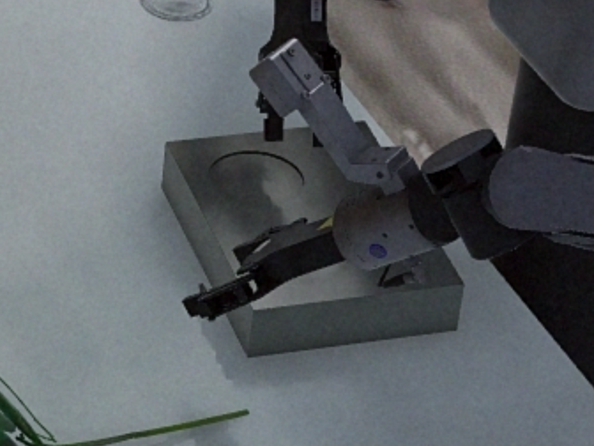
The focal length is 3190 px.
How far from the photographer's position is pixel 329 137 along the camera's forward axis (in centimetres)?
231.5

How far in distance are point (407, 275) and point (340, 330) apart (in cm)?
21.1

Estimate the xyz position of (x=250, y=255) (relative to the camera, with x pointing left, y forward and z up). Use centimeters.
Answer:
(3.6, 241.6, -2.5)

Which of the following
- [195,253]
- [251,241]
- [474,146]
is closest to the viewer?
[474,146]

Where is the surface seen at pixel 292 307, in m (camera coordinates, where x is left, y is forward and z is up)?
(0.004, 2.532, -0.067)

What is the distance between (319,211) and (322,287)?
105 mm

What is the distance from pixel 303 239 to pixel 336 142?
9.5cm

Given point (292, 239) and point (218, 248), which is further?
point (218, 248)

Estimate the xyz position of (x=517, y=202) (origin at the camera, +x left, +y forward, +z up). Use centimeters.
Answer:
(-15.5, 224.2, 1.4)

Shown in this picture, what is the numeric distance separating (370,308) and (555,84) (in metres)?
0.25

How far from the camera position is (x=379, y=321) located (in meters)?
2.57

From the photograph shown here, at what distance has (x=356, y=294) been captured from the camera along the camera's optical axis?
2.55 meters

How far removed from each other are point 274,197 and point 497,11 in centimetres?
24.7

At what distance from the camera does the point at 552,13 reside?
2.60 meters

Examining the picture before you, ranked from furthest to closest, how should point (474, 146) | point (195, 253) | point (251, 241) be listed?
point (195, 253)
point (251, 241)
point (474, 146)

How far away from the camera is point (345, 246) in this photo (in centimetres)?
233.9

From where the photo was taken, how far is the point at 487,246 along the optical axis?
89.70 inches

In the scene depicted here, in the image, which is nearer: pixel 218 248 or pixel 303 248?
pixel 303 248

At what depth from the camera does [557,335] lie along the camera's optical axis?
2800mm

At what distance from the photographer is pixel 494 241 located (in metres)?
2.27

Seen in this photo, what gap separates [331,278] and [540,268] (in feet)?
0.89

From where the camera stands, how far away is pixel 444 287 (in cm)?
257.3

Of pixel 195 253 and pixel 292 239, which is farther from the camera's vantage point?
pixel 195 253
